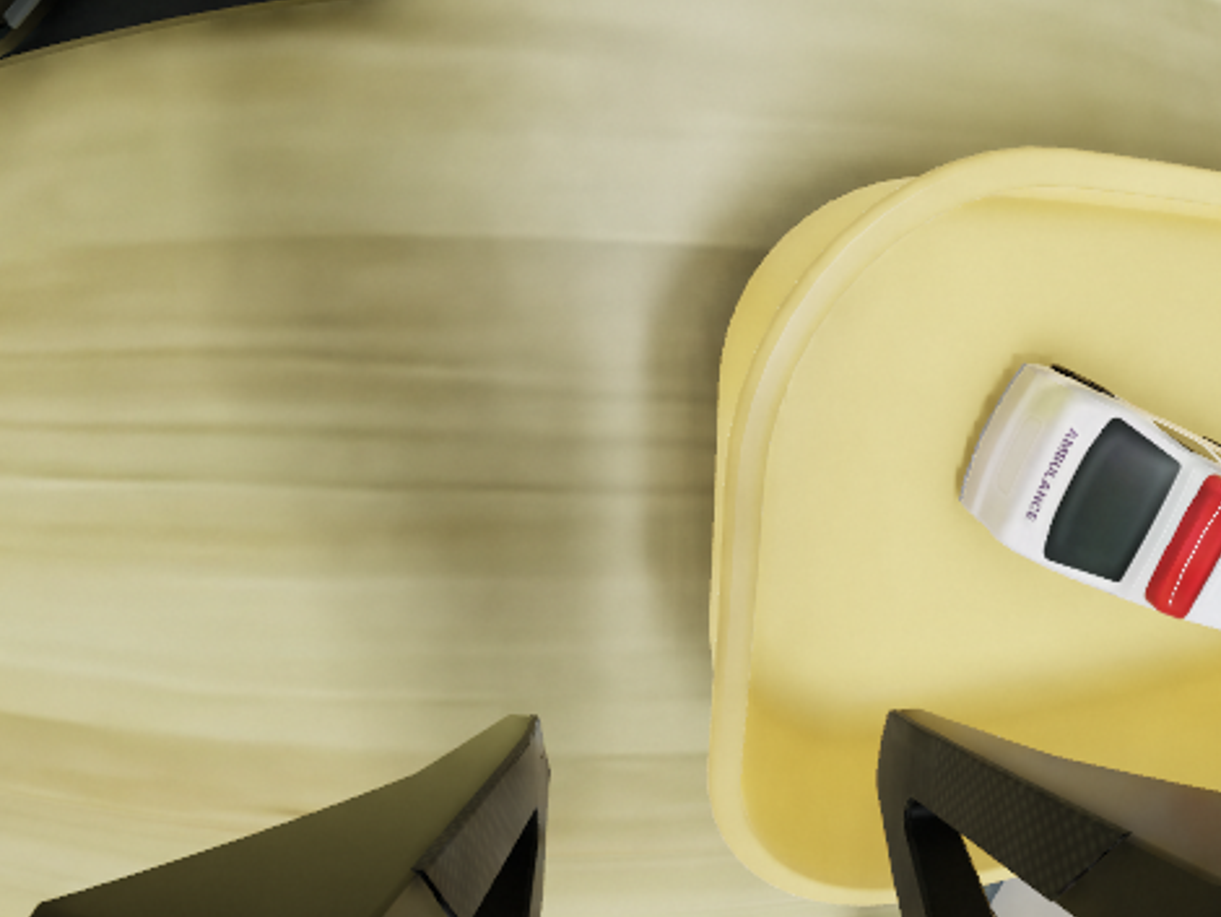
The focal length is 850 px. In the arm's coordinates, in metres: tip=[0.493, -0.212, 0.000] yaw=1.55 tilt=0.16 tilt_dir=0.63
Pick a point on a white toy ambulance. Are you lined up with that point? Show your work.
White toy ambulance: pixel (1053, 461)
Where the gripper would land: (647, 491)
Error right in the picture ~ 0.087 m
Error up in the picture ~ 0.016 m
Picture right, in the arm's axes = (cos(yaw), sin(yaw)) = (cos(1.55), sin(1.55)) = (0.021, 1.000)
Picture up, in the arm's axes = (-sin(yaw), cos(yaw)) = (-1.000, 0.021)
Move = error right * picture right + error up * picture up = 0.087 * (0.021, 1.000) + 0.016 * (-1.000, 0.021) = (-0.014, 0.087) m
Goal = tip + move = (0.493, -0.212) + (-0.014, 0.087) = (0.479, -0.125) m
Length of the move = sqrt((-0.014)**2 + 0.087**2) = 0.088 m
Lined up (within 0.02 m)? 0.088 >= 0.02, so no
